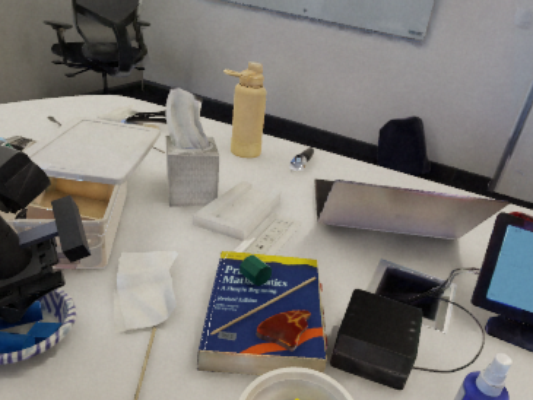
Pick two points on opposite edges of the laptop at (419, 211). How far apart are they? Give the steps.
Real size ≈ 40.2 cm
Opposite edges: (315, 199), (485, 220)
Size in the image = √((485 − 315)² + (220 − 199)²) = 171 px
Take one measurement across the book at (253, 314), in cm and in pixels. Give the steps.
Real size ≈ 18.3 cm
Opposite edges: (207, 310), (323, 320)
Size in the image = √((323 − 207)² + (320 − 310)²) = 116 px
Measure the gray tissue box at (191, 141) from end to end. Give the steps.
Real size ≈ 24.7 cm
Opposite edges: (190, 93), (193, 205)
Size in the image = √((193 − 190)² + (205 − 93)²) = 112 px
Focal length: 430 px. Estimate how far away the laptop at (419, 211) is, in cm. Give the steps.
Depth = focal length × real size / size in the image = 430 × 40.2 / 171 = 101.1 cm
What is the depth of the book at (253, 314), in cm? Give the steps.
Depth = focal length × real size / size in the image = 430 × 18.3 / 116 = 67.8 cm
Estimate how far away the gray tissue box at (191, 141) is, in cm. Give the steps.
Depth = focal length × real size / size in the image = 430 × 24.7 / 112 = 94.8 cm
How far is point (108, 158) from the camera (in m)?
0.881
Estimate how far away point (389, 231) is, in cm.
102.6
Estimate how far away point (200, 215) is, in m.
0.927
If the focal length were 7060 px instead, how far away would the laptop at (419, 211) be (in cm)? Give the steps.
Depth = focal length × real size / size in the image = 7060 × 40.2 / 171 = 1659.7 cm
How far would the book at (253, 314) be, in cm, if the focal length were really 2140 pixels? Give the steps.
Depth = focal length × real size / size in the image = 2140 × 18.3 / 116 = 337.6 cm
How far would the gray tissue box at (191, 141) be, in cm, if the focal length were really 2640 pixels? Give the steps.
Depth = focal length × real size / size in the image = 2640 × 24.7 / 112 = 582.2 cm
